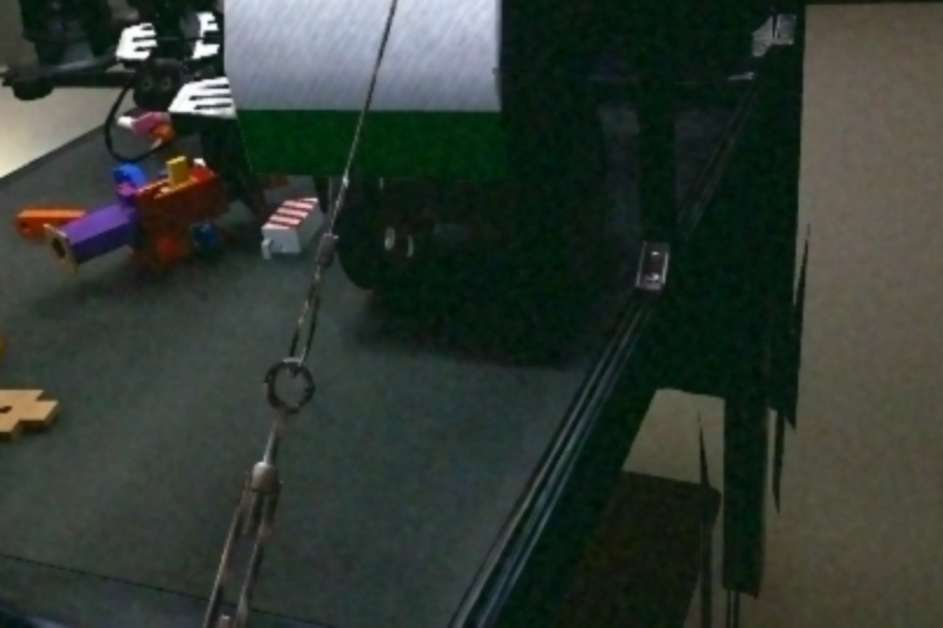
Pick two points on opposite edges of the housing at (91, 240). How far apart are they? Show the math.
True span ≈ 7.6 cm
Edge pixels: (51, 252), (142, 226)
Span in the image = √((142 - 51)² + (252 - 226)²) = 95 px
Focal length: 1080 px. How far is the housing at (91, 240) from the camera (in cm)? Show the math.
Depth = focal length × true span / span in the image = 1080 × 7.6 / 95 = 86.4 cm
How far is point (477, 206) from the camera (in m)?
0.772
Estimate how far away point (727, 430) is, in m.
1.415
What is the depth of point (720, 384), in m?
1.495
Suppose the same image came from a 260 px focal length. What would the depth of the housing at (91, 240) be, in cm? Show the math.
Depth = focal length × true span / span in the image = 260 × 7.6 / 95 = 20.8 cm
